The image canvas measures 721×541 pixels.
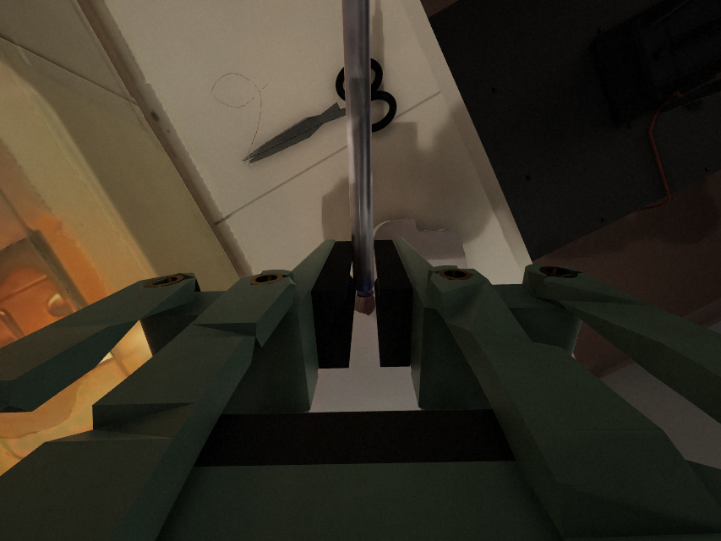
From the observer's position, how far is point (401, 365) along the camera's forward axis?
64 millimetres

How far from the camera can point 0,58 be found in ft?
0.35

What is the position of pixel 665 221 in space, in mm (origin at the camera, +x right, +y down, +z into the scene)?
(1094, -175, 887)

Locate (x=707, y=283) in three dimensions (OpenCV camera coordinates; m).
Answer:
(1.296, 0.050, 0.921)

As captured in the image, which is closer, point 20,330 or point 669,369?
point 669,369

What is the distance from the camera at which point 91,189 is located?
0.12 m

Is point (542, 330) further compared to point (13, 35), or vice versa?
point (13, 35)

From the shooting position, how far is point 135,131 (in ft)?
0.52

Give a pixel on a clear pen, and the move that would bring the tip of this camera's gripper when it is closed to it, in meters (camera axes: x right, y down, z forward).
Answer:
(356, 116), offset (-0.003, -0.048, -0.023)

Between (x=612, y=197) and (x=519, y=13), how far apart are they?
0.41 metres

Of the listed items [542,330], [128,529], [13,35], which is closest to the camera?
[128,529]

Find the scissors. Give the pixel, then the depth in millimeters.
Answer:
[319,120], 174 millimeters

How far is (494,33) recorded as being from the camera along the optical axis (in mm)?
486

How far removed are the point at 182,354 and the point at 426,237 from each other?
15.4 centimetres

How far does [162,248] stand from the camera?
0.451 ft

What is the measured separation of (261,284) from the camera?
0.154 ft

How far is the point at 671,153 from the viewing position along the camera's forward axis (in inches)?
20.19

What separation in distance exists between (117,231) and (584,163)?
73.1cm

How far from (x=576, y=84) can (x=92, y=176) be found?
0.74m
